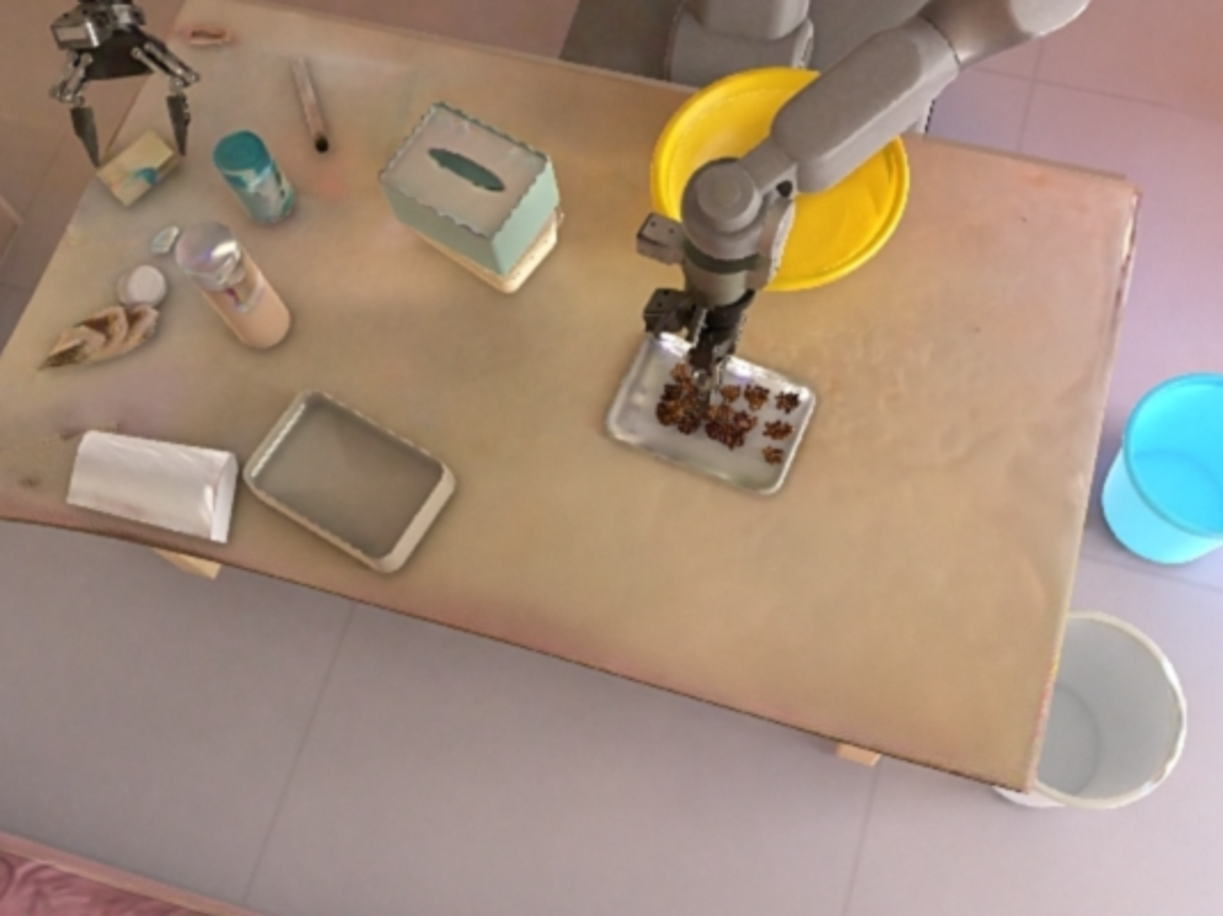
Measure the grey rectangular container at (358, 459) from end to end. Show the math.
Real size ≈ 22.0 cm
Opposite edges: (270, 430), (427, 526)
Size in pixels = √((427 - 270)² + (526 - 430)²) = 184 px
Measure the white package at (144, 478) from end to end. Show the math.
Real size ≈ 18.7 cm
Opposite edges: (75, 463), (233, 498)
Size in pixels = √((233 - 75)² + (498 - 463)²) = 162 px
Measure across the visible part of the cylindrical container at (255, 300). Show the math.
Real size ≈ 6.4 cm
Opposite edges: (227, 322), (272, 288)
Size in pixels = √((272 - 227)² + (322 - 288)²) = 56 px
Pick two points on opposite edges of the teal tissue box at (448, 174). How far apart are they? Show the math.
Real size ≈ 18.5 cm
Opposite edges: (398, 147), (542, 225)
Size in pixels = √((542 - 398)² + (225 - 147)²) = 164 px
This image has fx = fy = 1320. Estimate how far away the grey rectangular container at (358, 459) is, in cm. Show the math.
Depth = focal length · real size / size in pixels = 1320 · 22.0 / 184 = 157.8 cm
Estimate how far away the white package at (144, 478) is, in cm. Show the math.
Depth = focal length · real size / size in pixels = 1320 · 18.7 / 162 = 152.4 cm
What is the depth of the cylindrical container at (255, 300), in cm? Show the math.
Depth = focal length · real size / size in pixels = 1320 · 6.4 / 56 = 150.9 cm
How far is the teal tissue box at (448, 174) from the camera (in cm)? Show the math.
Depth = focal length · real size / size in pixels = 1320 · 18.5 / 164 = 148.9 cm
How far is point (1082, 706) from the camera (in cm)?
187.9
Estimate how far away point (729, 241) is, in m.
1.22
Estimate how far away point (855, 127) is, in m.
1.20
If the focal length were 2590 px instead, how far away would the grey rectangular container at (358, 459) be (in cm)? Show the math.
Depth = focal length · real size / size in pixels = 2590 · 22.0 / 184 = 309.7 cm
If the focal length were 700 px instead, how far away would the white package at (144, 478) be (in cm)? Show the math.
Depth = focal length · real size / size in pixels = 700 · 18.7 / 162 = 80.8 cm
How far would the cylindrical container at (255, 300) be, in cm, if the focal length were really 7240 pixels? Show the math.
Depth = focal length · real size / size in pixels = 7240 · 6.4 / 56 = 827.4 cm
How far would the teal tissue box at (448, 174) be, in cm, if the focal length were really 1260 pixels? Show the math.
Depth = focal length · real size / size in pixels = 1260 · 18.5 / 164 = 142.1 cm
